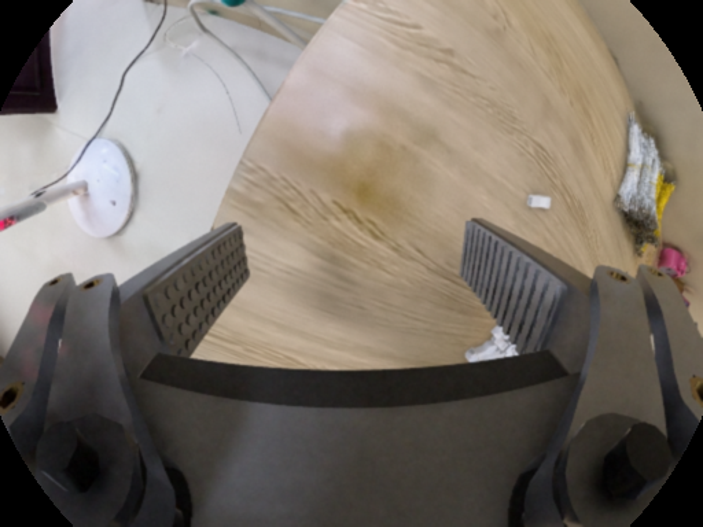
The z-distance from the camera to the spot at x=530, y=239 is 0.215 metres.
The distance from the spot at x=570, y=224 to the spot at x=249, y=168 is 0.317 metres.
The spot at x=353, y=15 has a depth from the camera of 0.118 metres.
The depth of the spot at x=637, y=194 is 0.203 metres.
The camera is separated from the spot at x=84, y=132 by 0.562 metres.
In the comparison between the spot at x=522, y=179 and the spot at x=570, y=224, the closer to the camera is the spot at x=522, y=179.
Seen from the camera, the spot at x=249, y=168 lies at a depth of 0.149 metres.
